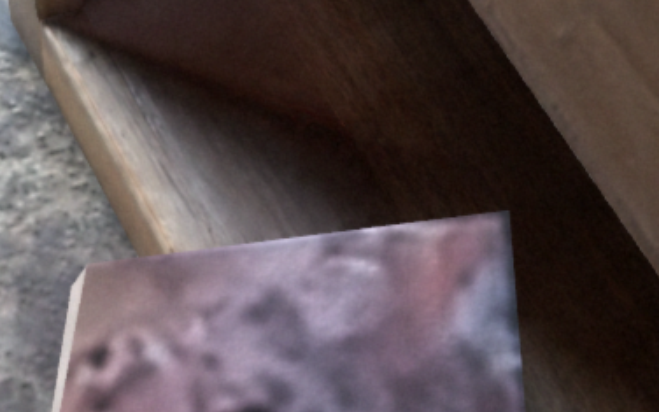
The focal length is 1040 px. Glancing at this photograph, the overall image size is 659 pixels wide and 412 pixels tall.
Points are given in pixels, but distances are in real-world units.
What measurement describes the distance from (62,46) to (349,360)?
0.525 m

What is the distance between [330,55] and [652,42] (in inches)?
18.65

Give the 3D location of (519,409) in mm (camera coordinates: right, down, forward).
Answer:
(21, 23, 118)

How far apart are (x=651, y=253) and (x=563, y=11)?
5.0 centimetres

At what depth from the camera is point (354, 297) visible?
0.129 meters

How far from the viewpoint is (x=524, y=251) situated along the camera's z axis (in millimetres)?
618

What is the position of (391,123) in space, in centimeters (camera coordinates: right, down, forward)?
(3.8, -5.0, 63.8)

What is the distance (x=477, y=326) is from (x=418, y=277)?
0.010 metres

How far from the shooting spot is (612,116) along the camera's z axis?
201 mm

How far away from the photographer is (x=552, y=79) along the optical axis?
213 millimetres

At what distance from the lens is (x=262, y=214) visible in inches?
23.23

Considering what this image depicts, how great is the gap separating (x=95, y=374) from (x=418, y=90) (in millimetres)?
537

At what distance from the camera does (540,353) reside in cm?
59.0

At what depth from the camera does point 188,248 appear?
0.571 meters

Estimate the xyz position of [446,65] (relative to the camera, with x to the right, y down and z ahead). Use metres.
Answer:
(0.074, -0.089, 0.667)

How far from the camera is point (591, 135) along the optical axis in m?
0.209

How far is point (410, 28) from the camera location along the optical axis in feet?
2.211
